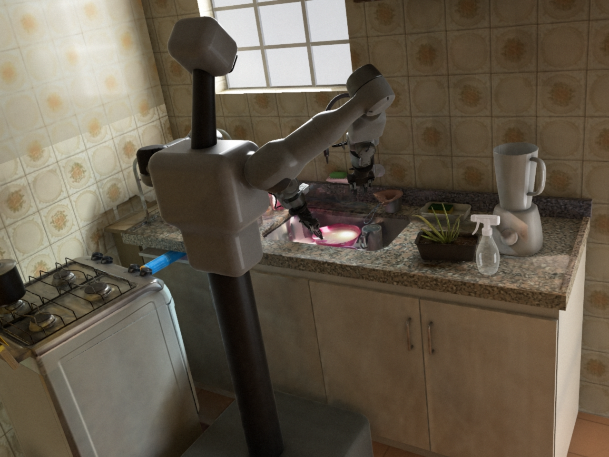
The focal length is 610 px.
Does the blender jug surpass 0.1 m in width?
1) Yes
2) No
1
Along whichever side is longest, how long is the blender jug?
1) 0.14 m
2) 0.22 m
2
